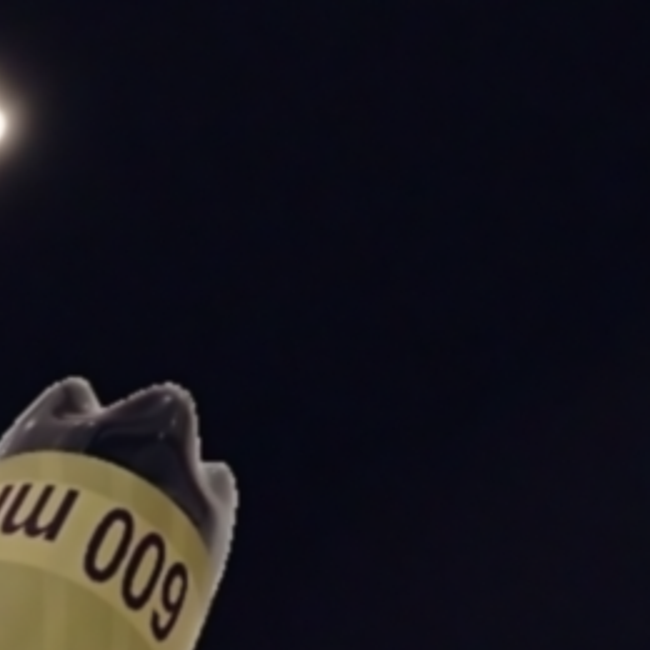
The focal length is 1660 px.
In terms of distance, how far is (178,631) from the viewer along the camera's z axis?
1.215ft

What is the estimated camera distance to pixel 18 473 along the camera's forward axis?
1.236 ft

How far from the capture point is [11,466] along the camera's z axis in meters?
0.381

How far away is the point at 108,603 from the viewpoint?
35.3 centimetres

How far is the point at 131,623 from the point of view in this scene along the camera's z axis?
1.164 ft

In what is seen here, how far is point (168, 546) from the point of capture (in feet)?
1.228
